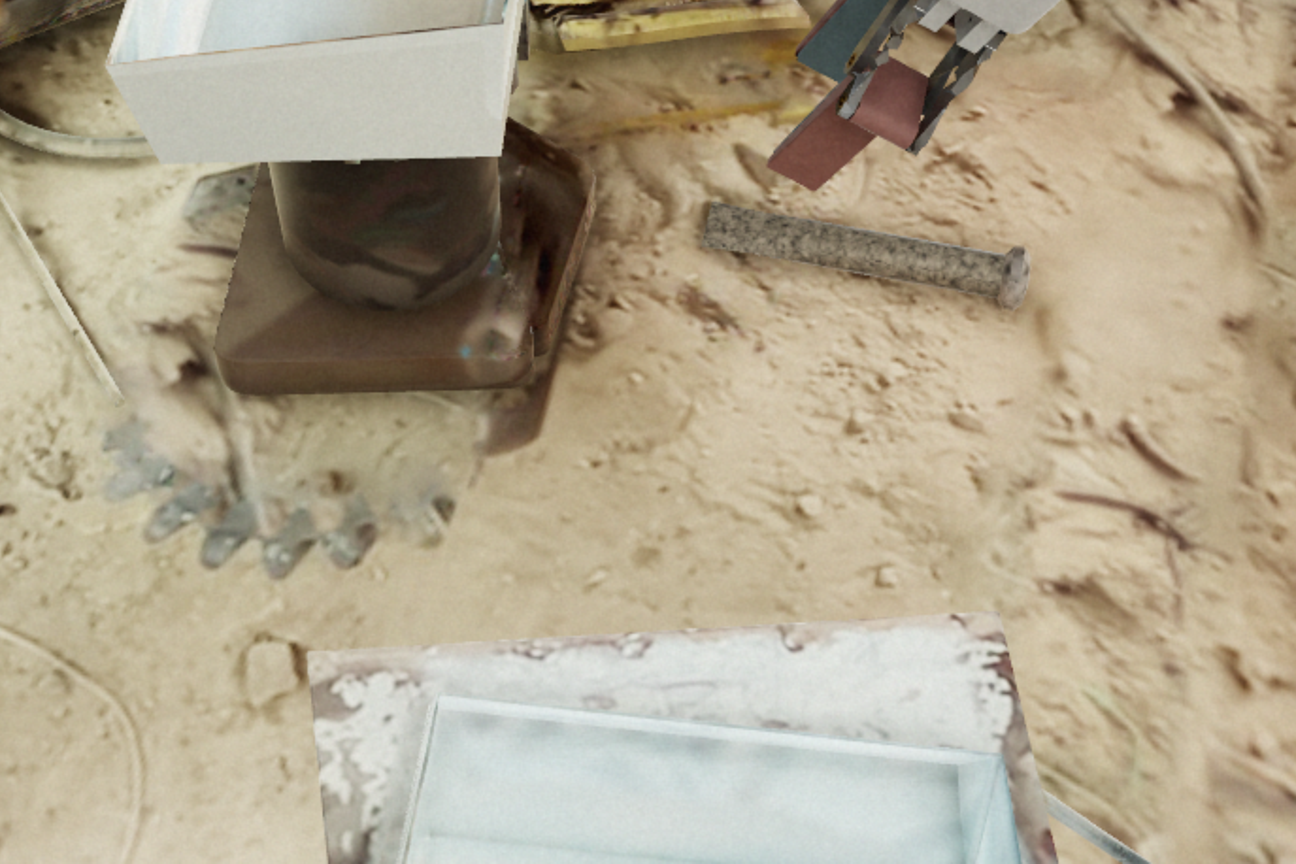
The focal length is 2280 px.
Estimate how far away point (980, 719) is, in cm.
66.1
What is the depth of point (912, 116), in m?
0.755
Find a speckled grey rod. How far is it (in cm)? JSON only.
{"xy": [830, 238], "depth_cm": 91.5}
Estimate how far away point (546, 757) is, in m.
0.647
